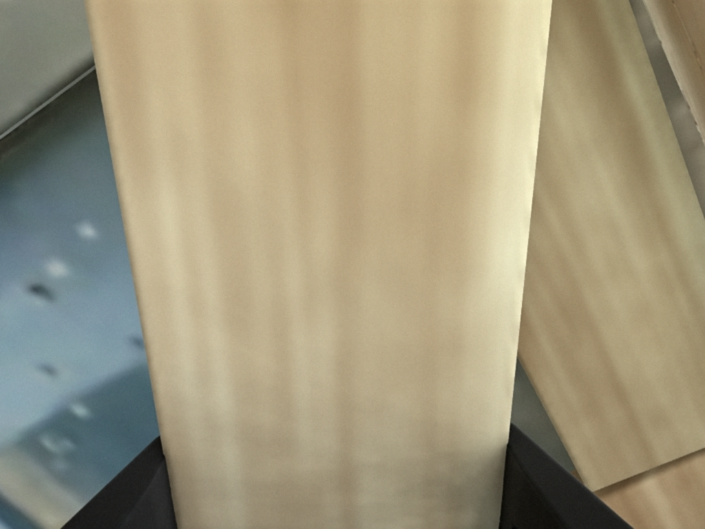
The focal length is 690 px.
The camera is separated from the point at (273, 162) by 77 millimetres.
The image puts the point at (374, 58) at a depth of 72 millimetres.
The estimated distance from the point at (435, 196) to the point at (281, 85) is 21 millimetres.
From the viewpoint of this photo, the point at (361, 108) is 75 millimetres away.
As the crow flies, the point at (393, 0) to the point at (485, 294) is 36 millimetres.
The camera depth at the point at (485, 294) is 85 millimetres.
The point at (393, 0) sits 70 millimetres from the camera.
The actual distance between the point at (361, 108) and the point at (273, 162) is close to 11 millimetres.
